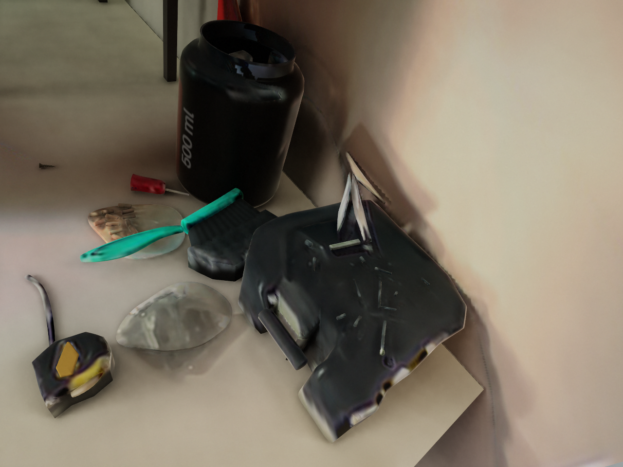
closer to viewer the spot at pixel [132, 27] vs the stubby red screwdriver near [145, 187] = The stubby red screwdriver near [145, 187].
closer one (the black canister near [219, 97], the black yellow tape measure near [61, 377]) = The black yellow tape measure.
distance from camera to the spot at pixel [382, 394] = 35.1 cm.
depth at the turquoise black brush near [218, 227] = 48.1 cm.
